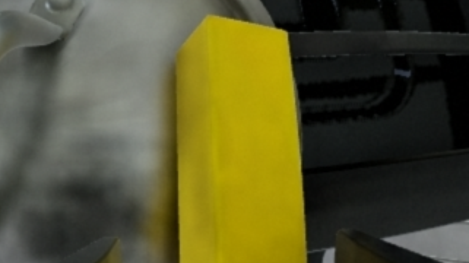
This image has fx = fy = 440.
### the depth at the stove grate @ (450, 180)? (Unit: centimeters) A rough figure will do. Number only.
15

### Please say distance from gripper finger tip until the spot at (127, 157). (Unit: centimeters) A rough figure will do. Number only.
5

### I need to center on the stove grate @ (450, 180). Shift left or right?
right

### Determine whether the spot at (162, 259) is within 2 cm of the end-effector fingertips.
no

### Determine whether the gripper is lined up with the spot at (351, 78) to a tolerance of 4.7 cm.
no

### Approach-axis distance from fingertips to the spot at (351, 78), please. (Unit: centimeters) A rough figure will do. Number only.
10

